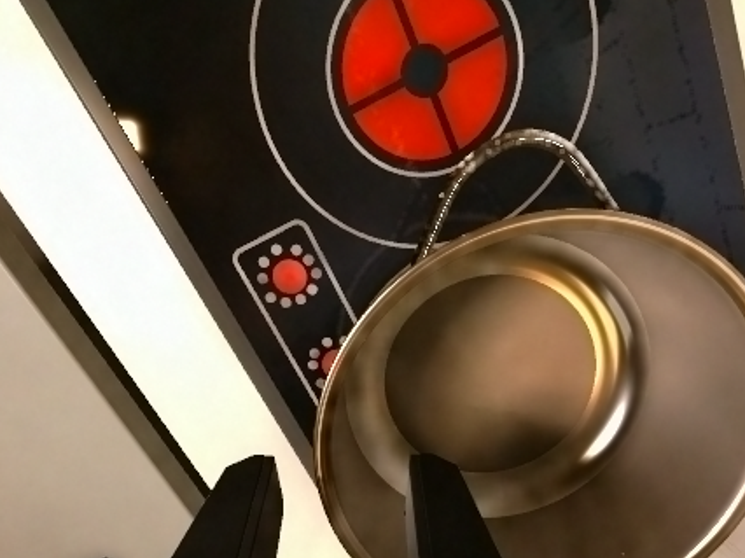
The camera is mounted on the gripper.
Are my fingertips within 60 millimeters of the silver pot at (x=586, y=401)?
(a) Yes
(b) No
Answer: b
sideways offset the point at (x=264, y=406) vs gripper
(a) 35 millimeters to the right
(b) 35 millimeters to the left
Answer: b
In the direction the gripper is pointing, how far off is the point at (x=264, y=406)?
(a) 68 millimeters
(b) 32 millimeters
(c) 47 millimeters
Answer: c
